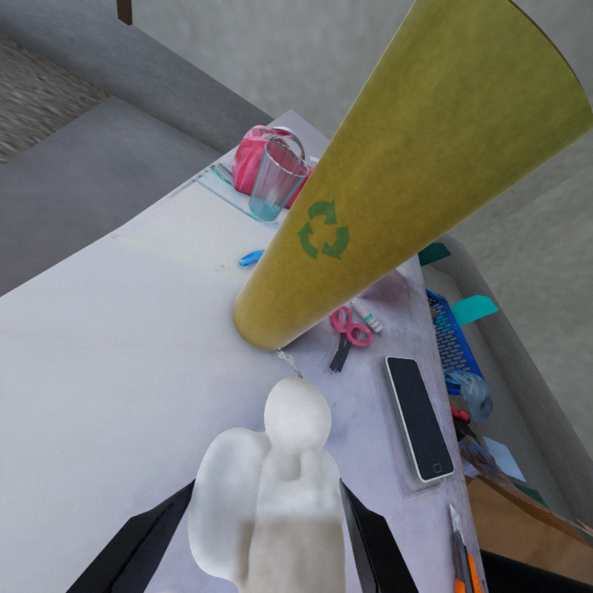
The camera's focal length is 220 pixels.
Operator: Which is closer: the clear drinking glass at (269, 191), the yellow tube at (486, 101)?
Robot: The yellow tube.
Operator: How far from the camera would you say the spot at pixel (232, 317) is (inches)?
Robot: 10.2 inches.
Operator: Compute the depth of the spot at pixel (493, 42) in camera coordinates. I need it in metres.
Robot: 0.067 metres.
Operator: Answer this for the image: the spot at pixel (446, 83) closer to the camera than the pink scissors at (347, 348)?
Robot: Yes.
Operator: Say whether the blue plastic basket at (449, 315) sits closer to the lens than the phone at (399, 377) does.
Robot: No.
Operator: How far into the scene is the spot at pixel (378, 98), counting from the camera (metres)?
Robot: 0.093 metres.
